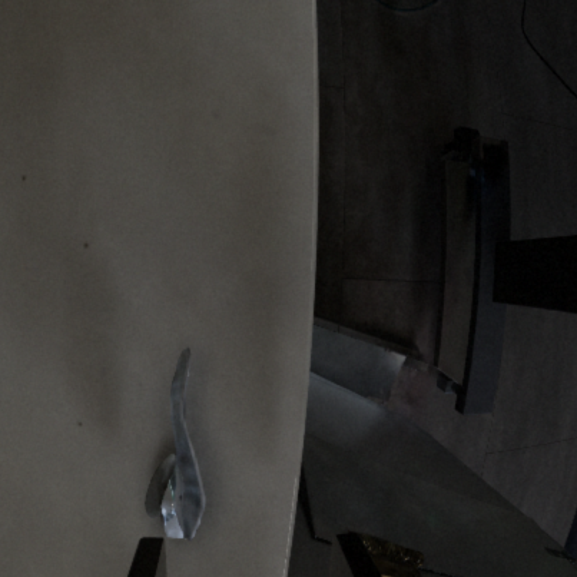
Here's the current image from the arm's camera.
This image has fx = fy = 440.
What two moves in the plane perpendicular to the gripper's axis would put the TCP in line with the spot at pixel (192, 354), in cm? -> left by 1.6 centimetres / up by 5.1 centimetres
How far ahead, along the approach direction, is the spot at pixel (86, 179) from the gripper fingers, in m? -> approximately 0.033 metres
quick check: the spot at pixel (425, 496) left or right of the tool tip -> right
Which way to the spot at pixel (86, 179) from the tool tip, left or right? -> left
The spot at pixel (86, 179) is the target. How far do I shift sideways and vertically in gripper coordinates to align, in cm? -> left by 5.0 centimetres / up by 10.5 centimetres
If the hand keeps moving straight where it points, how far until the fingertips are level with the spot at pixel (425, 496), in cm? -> approximately 24.8 centimetres
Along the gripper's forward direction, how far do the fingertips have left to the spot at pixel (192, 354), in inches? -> approximately 1.3 inches
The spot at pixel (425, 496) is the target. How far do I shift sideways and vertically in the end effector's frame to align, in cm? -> right by 17.8 centimetres / down by 13.1 centimetres
